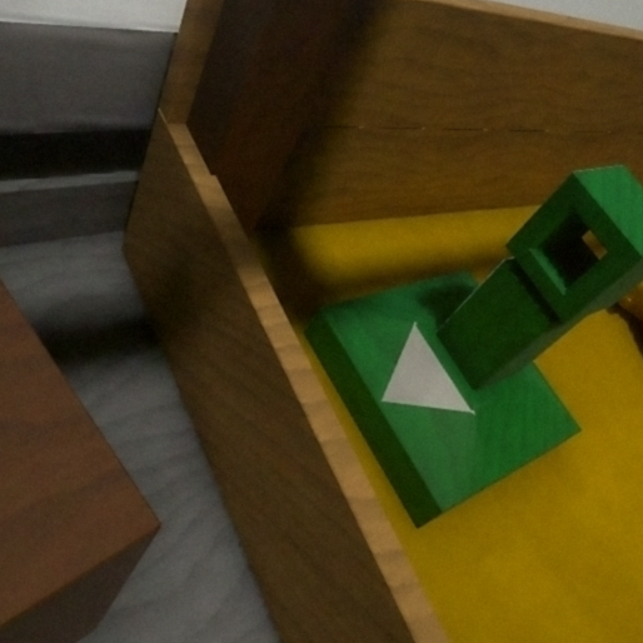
What's the camera's distance to the spot at pixel x=295, y=370? Reply in plain English. 10.9 cm or so.
distance from camera to the spot at pixel x=50, y=542? Reply in plain English. Approximately 6.7 cm.
Quick one: depth of the spot at pixel x=556, y=252? Reply in plain English. Its depth is about 12.7 cm.
Tell which is farther away: the spot at pixel x=598, y=140 or the spot at pixel x=199, y=295. Reply in plain English. The spot at pixel x=598, y=140 sits farther back.
